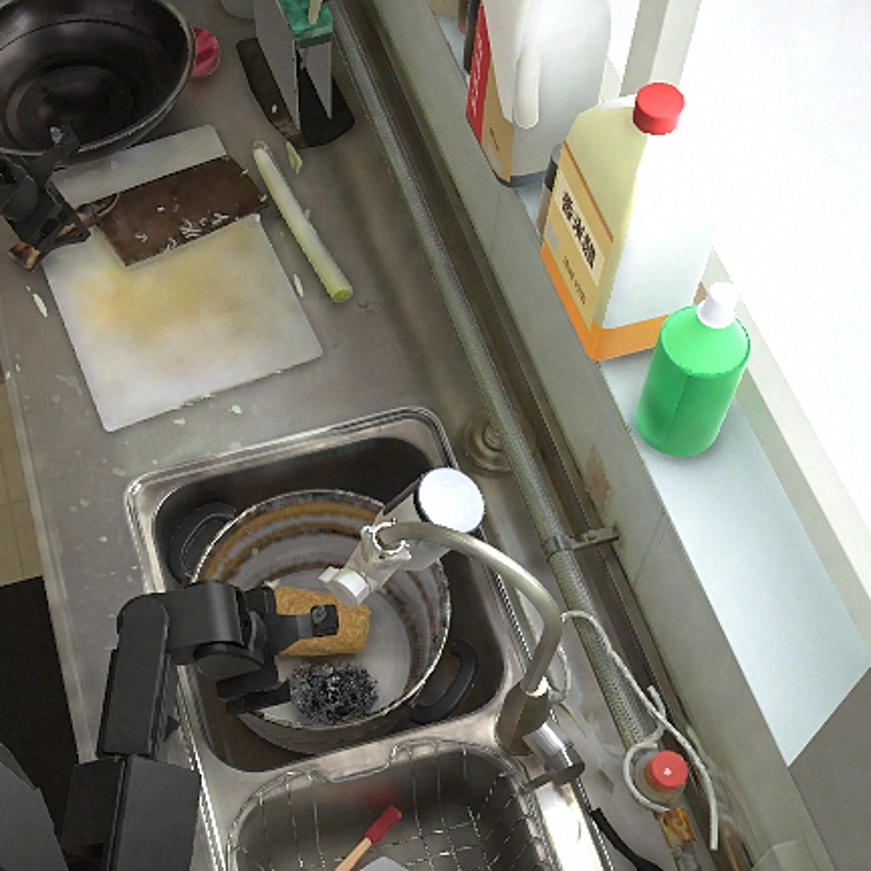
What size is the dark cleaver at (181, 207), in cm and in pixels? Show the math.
Physical size ~ 20.8 cm
Edge pixels: (103, 235), (253, 183)
Size in pixels = sqrt((253 - 103)**2 + (235 - 183)**2) = 159 px
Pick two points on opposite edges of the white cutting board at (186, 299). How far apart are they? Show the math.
Physical size ~ 27.7 cm
Edge pixels: (70, 341), (280, 266)
Size in pixels = sqrt((280 - 70)**2 + (341 - 266)**2) = 223 px
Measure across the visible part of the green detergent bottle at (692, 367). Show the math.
Physical size ~ 7.9 cm
Edge pixels: (653, 354), (739, 383)
Size in pixels = sqrt((739 - 653)**2 + (383 - 354)**2) = 91 px
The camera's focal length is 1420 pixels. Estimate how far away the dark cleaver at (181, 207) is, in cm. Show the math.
Distance from the camera = focal length * physical size / size in pixels = 1420 * 20.8 / 159 = 185.8 cm
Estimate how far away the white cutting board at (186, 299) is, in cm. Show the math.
Distance from the camera = focal length * physical size / size in pixels = 1420 * 27.7 / 223 = 176.4 cm
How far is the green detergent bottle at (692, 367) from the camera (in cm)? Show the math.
Distance from the camera = focal length * physical size / size in pixels = 1420 * 7.9 / 91 = 123.3 cm
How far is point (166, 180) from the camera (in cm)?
185.1
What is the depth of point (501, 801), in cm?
148.2
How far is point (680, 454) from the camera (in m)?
1.343
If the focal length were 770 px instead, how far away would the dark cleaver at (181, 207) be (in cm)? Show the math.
Distance from the camera = focal length * physical size / size in pixels = 770 * 20.8 / 159 = 100.7 cm
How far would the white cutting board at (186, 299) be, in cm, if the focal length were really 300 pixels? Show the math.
Distance from the camera = focal length * physical size / size in pixels = 300 * 27.7 / 223 = 37.3 cm
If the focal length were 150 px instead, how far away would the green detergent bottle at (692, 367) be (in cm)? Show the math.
Distance from the camera = focal length * physical size / size in pixels = 150 * 7.9 / 91 = 13.0 cm
